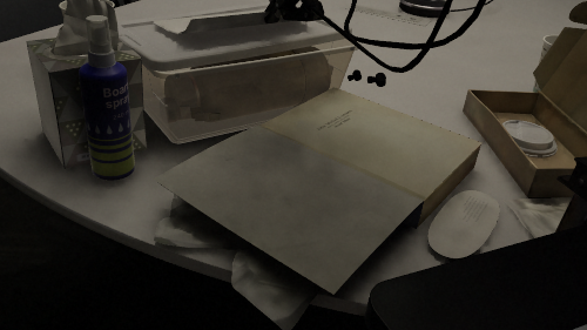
Input: The white paper at pixel 209,21 and the book at pixel 342,208: which one is nearer to the camera?
Output: The book is nearer.
Input: How far into the scene is the blue spray bottle at pixel 101,100, counting from the camera?
Output: Looks like 55.3 cm.
Input: How far back from the lens is point 554,78?
Output: Its depth is about 84.9 cm.
Input: Which sits further from the lens, point 568,49 or point 323,302?
Output: My answer is point 568,49.
Input: Which is farther from the spot the photo was taken from, point 338,270 or point 15,29?
Output: Point 15,29 lies farther out.
